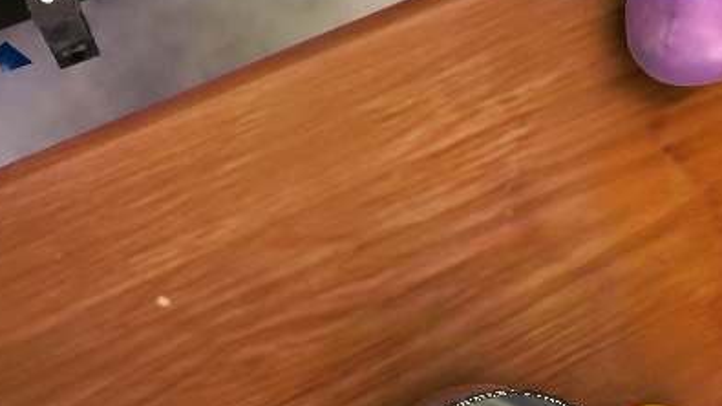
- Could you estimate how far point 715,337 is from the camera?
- ~46.9 cm
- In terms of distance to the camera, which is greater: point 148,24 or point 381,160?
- point 148,24
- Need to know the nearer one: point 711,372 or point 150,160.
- point 150,160
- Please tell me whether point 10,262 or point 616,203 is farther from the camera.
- point 616,203
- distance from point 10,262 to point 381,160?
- ~16.7 cm
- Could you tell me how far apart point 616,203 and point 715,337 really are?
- ~9.4 cm
